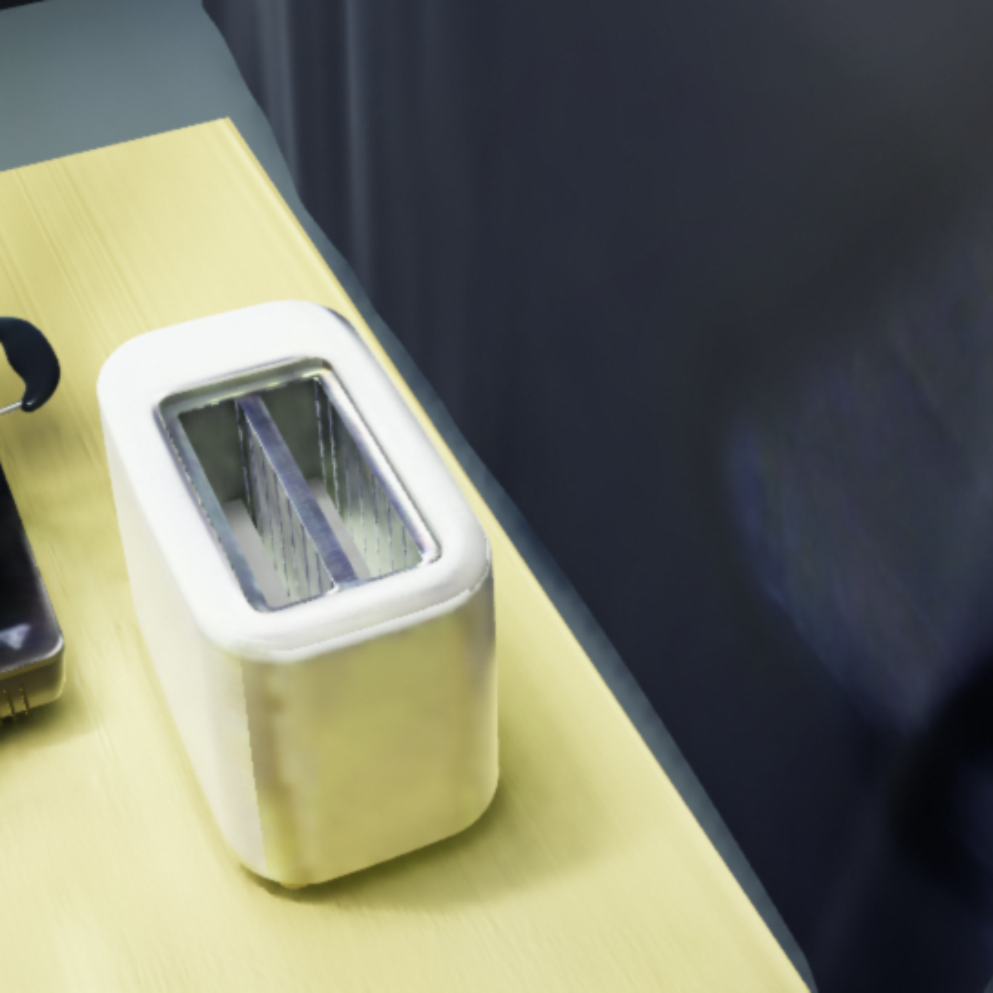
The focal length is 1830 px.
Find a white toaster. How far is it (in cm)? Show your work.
Position in the image: (255, 536)
Opposite edges: (225, 313), (404, 852)
Apparent size = √((404 - 225)² + (852 - 313)²) = 568 px
Physical size ≈ 27.1 cm
Distance = focal length · physical size / apparent size = 1830 · 27.1 / 568 = 87.3 cm
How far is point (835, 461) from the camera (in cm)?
129.6
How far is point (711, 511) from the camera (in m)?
1.503
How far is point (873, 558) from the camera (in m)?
1.267
